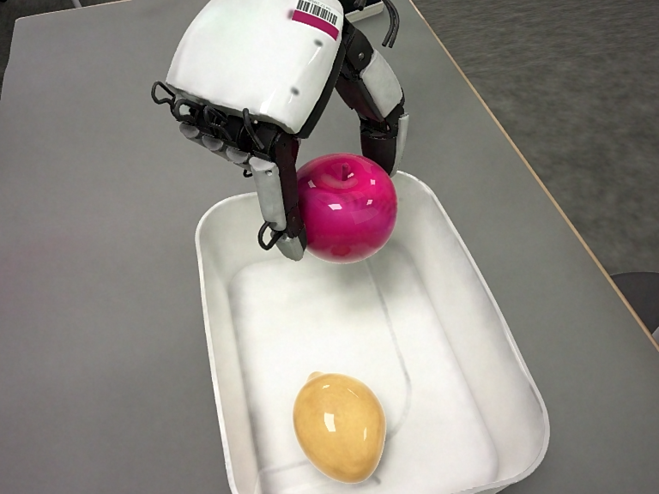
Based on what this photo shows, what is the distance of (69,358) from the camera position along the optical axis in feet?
1.626

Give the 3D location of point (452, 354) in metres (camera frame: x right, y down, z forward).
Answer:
(0.105, 0.092, 0.478)

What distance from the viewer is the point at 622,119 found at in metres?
1.883

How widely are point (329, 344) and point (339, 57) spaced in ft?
0.859

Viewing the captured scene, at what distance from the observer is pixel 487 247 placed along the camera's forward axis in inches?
22.03

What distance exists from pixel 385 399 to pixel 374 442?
0.072m

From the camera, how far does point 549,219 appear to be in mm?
580

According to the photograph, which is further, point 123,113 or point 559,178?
point 559,178

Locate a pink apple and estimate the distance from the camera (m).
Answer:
(360, 216), 0.360 m

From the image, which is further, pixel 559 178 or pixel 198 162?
pixel 559 178

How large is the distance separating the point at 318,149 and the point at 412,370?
0.299 m

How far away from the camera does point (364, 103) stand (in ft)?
1.189

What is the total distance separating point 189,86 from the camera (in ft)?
1.018

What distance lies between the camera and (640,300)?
1180mm

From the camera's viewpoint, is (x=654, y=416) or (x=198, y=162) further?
(x=198, y=162)

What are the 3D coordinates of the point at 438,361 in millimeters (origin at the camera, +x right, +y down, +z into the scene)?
(93, 98, 480)

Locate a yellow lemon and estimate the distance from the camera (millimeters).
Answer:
[347,449], 381 millimeters

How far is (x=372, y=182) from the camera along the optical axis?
37.2 cm

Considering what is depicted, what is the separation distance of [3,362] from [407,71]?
57.9 cm
